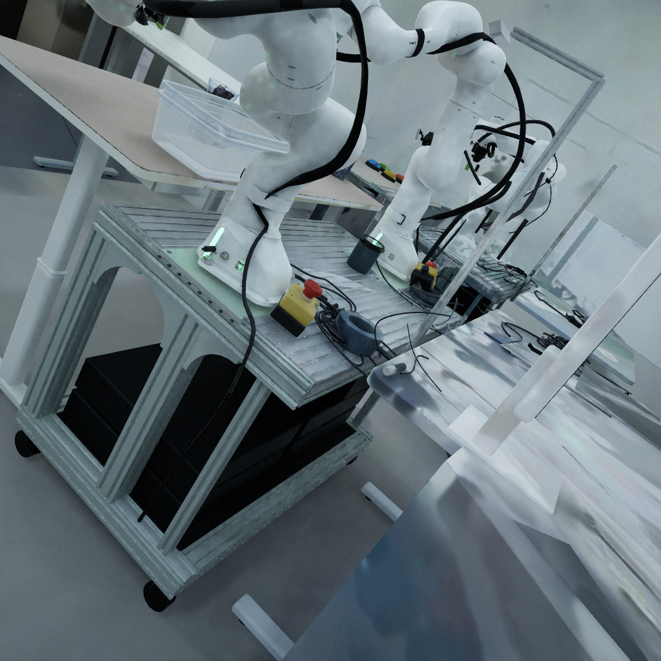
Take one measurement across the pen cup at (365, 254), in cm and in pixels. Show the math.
True size ≈ 7.8 cm
Edge pixels: (354, 247), (375, 261)
Size in the image = √((375 - 354)² + (261 - 247)²) = 25 px
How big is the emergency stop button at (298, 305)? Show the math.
True size ≈ 10.8 cm
Edge pixels: (282, 325), (317, 283)
Size in the image = √((317 - 282)² + (325 - 283)²) = 55 px
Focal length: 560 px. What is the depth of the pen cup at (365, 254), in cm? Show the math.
Depth = focal length × true size / size in the image = 560 × 7.8 / 25 = 174.7 cm
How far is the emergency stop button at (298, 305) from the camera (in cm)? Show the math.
Depth = focal length × true size / size in the image = 560 × 10.8 / 55 = 110.0 cm
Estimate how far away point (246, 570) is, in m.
1.521
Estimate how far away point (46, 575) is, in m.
1.233
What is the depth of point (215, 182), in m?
1.234
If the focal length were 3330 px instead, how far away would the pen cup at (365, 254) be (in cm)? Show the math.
Depth = focal length × true size / size in the image = 3330 × 7.8 / 25 = 1039.0 cm
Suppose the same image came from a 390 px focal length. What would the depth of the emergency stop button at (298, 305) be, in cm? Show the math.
Depth = focal length × true size / size in the image = 390 × 10.8 / 55 = 76.6 cm
